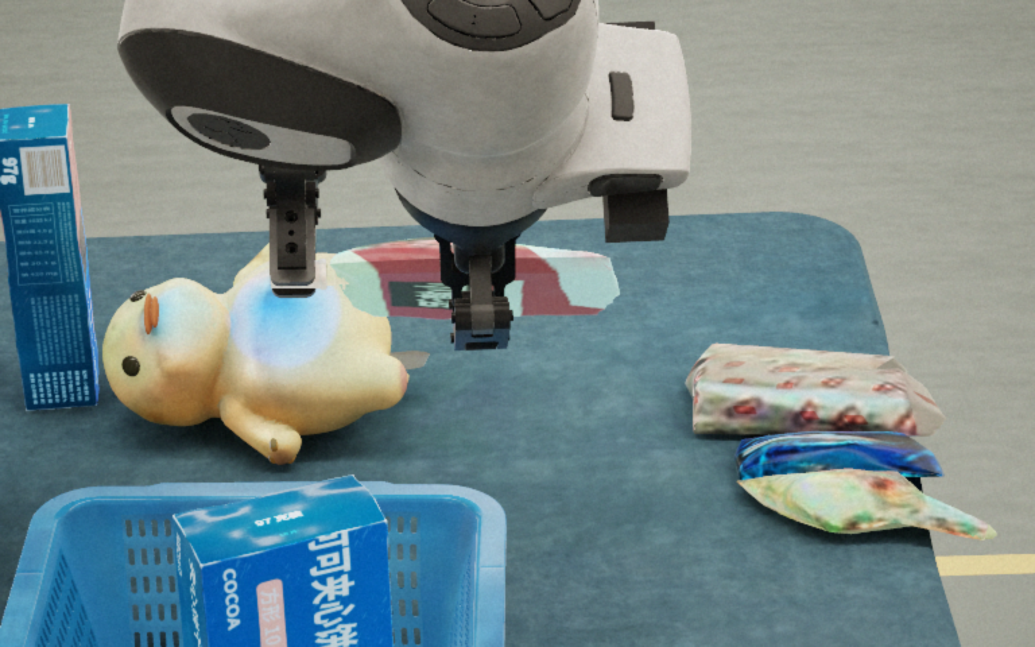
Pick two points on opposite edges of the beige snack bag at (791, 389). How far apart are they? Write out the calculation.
Real span ≈ 16.4 cm
Endpoints: (687, 388), (929, 392)
Span in the image = √((929 - 687)² + (392 - 388)²) = 242 px
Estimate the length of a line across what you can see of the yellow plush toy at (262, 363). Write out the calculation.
Real span ≈ 16.8 cm
Endpoints: (138, 290), (357, 420)
Span in the image = √((357 - 138)² + (420 - 290)²) = 255 px
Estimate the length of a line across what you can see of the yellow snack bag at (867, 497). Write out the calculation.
Real span ≈ 4.1 cm
Endpoints: (866, 532), (869, 470)
Span in the image = √((869 - 866)² + (532 - 470)²) = 62 px
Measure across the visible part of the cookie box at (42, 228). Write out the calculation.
Real span ≈ 21.2 cm
Endpoints: (29, 106), (63, 408)
Span in the image = √((63 - 29)² + (408 - 106)²) = 304 px
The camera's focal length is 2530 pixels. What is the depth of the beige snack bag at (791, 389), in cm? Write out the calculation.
Distance = focal length · real span / span in the image = 2530 · 16.4 / 242 = 171.5 cm
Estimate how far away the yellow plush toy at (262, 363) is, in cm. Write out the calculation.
Distance = focal length · real span / span in the image = 2530 · 16.8 / 255 = 166.7 cm
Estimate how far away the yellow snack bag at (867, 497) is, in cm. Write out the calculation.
Distance = focal length · real span / span in the image = 2530 · 4.1 / 62 = 167.3 cm
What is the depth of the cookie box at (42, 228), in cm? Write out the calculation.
Distance = focal length · real span / span in the image = 2530 · 21.2 / 304 = 176.4 cm
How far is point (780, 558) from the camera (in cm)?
157.0
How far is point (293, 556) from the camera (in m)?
1.22
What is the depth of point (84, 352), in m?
1.72
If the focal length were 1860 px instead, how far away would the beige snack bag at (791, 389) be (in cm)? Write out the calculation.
Distance = focal length · real span / span in the image = 1860 · 16.4 / 242 = 126.0 cm
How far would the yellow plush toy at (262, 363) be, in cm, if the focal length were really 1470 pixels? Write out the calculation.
Distance = focal length · real span / span in the image = 1470 · 16.8 / 255 = 96.8 cm
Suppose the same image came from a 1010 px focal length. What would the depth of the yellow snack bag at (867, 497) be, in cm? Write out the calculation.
Distance = focal length · real span / span in the image = 1010 · 4.1 / 62 = 66.8 cm
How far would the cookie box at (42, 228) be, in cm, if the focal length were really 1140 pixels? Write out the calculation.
Distance = focal length · real span / span in the image = 1140 · 21.2 / 304 = 79.5 cm
